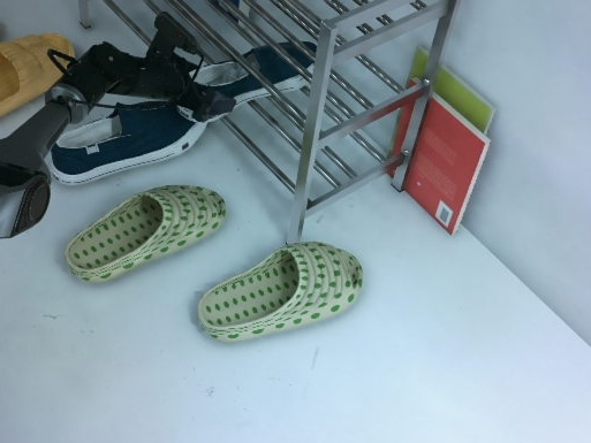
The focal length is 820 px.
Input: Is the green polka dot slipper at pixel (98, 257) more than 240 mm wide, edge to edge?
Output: no
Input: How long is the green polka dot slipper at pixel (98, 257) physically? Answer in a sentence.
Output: It's 252 mm long.
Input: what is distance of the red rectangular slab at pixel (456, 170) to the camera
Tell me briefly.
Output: Maybe 1210 mm.
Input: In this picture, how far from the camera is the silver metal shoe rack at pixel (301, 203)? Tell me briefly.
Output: 1154 mm from the camera.
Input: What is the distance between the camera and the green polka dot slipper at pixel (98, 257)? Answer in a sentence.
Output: It's 1181 mm away.
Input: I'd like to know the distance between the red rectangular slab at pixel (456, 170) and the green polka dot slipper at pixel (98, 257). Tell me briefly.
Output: Looks like 535 mm.
